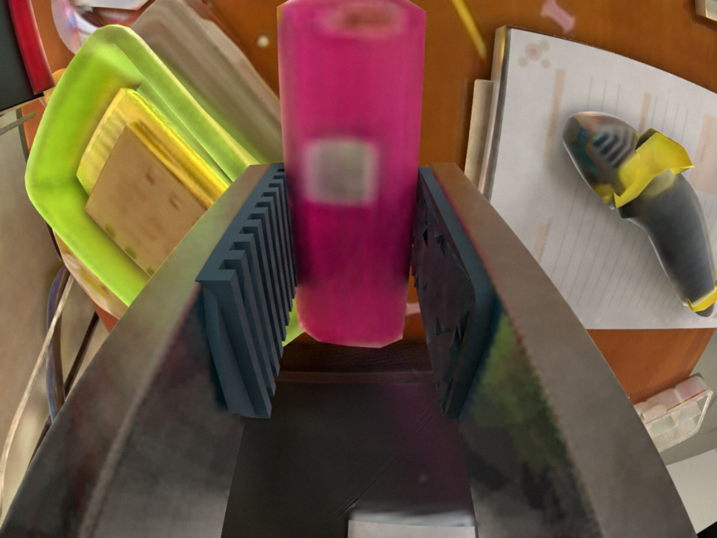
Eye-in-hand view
Which one is farther, camera-wise: the beige cable at (54, 320) or the bright pink lighter at (336, 120)? Use a full sentence.
Answer: Looking at the beige cable at (54, 320) and the bright pink lighter at (336, 120), the one further back is the beige cable.
Which one is farther, camera-wise: the yellow rectangular block at (214, 188) or the spot at pixel (218, 203)? Use a full sentence.
Answer: Looking at the yellow rectangular block at (214, 188) and the spot at pixel (218, 203), the one further back is the yellow rectangular block at (214, 188).
Which one is farther, camera-wise: the dark brown cable at (83, 348) or the spot at pixel (87, 119)? Use a full sentence.
Answer: Looking at the dark brown cable at (83, 348) and the spot at pixel (87, 119), the one further back is the dark brown cable at (83, 348).
Which one is farther, camera-wise: the spot at pixel (390, 486) or the spot at pixel (213, 60)? Use a full sentence.
Answer: Looking at the spot at pixel (390, 486) and the spot at pixel (213, 60), the one further back is the spot at pixel (390, 486).
Which one is farther, camera-wise: the spot at pixel (108, 520) or the spot at pixel (343, 48)? Use a full sentence.
Answer: Looking at the spot at pixel (108, 520) and the spot at pixel (343, 48), the one further back is the spot at pixel (343, 48).
Could you estimate how far the spot at pixel (49, 316) is from the camera, in inches? Use a full sentence.
Answer: The distance from the camera to the spot at pixel (49, 316) comes out to 9.1 inches.
need distance the yellow rectangular block at (214, 188) to the dark brown cable at (83, 348)
Report lengths in inches. Use a full sentence.
Answer: The vector from the yellow rectangular block at (214, 188) to the dark brown cable at (83, 348) has a length of 9.9 inches.
How far apart, point to point, are the bright pink lighter at (336, 120) and the beige cable at (54, 320), in inches? Use a full sentence.
Answer: A straight line from the bright pink lighter at (336, 120) to the beige cable at (54, 320) would be 11.1 inches long.
